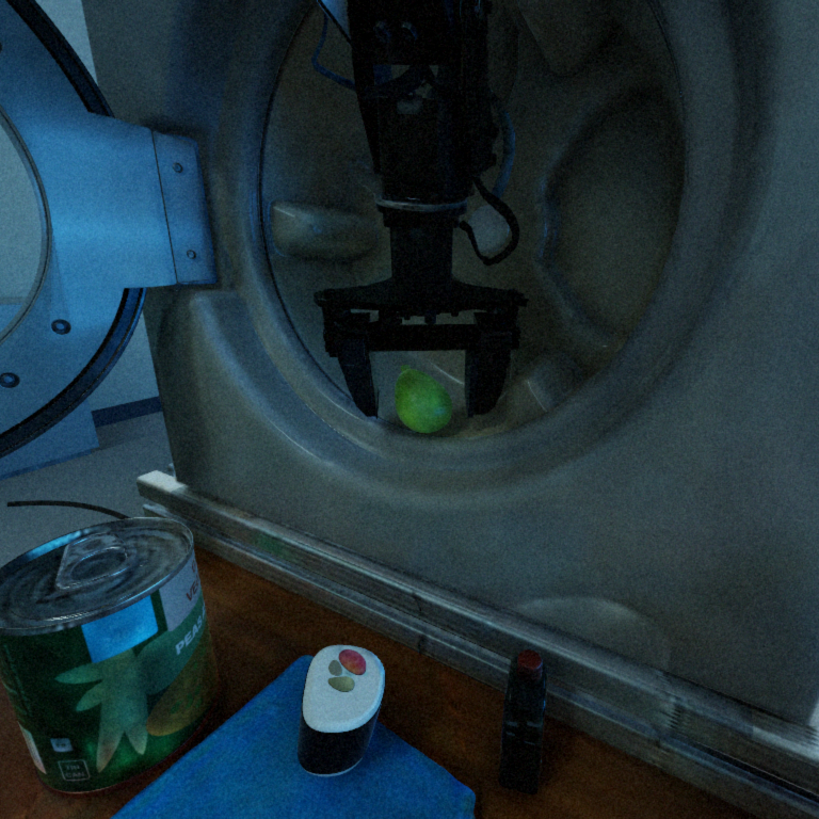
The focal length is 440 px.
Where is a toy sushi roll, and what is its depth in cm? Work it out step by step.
Location: (338, 676)
Endpoints: (301, 705), (377, 717)
Span in the image = √((377 − 301)² + (717 − 705)²) = 77 px
Physical span ≈ 2.8 cm
Distance from the camera = focal length × physical span ÷ span in the image = 440 × 2.8 ÷ 77 = 16.0 cm
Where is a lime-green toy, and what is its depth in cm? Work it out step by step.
Location: (412, 391)
Endpoints: (394, 390), (450, 414)
Span in the image = √((450 − 394)² + (414 − 390)²) = 61 px
Physical span ≈ 3.4 cm
Distance from the camera = focal length × physical span ÷ span in the image = 440 × 3.4 ÷ 61 = 24.5 cm
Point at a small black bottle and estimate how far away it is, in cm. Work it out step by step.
Location: (518, 719)
Endpoints: (502, 723), (543, 727)
Span in the image = √((543 − 502)² + (727 − 723)²) = 41 px
Physical span ≈ 1.5 cm
Distance from the camera = focal length × physical span ÷ span in the image = 440 × 1.5 ÷ 41 = 16.1 cm
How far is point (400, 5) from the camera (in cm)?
14.3
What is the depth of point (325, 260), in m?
0.313
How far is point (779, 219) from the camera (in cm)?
12.2
